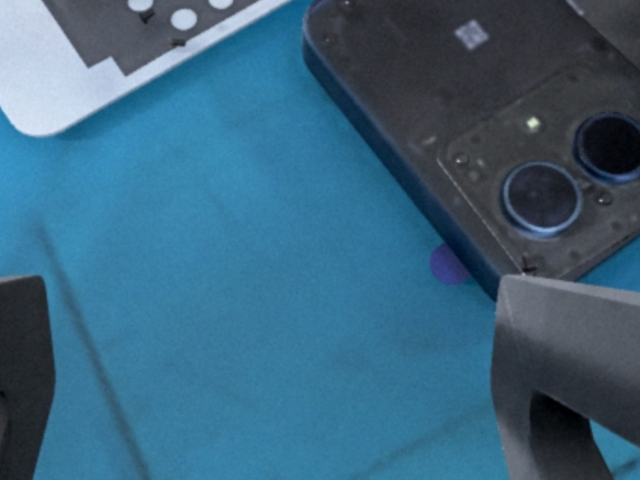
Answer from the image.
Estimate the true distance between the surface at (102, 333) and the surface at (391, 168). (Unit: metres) Roughly 0.062 m.
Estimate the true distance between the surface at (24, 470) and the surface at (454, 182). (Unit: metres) Roughly 0.093 m.
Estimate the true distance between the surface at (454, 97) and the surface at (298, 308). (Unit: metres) Roughly 0.049 m.
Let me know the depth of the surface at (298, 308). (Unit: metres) I'd say 0.153 m.
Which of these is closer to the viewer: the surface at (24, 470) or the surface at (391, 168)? That would be the surface at (24, 470).
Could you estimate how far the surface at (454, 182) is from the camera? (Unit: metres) Roughly 0.151 m from the viewpoint.
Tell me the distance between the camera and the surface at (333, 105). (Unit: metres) 0.169 m.
